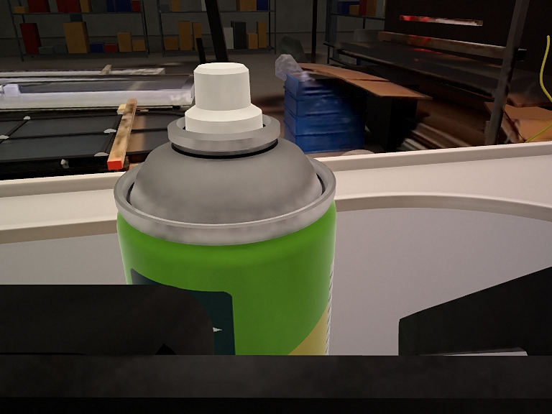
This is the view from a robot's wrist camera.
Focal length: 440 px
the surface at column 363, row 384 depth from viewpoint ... 0.02 meters
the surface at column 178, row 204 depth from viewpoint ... 0.11 meters
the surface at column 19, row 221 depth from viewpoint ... 0.44 meters
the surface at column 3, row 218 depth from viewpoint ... 0.45 meters
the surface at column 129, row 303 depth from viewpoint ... 0.04 meters
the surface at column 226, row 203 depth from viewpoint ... 0.11 meters
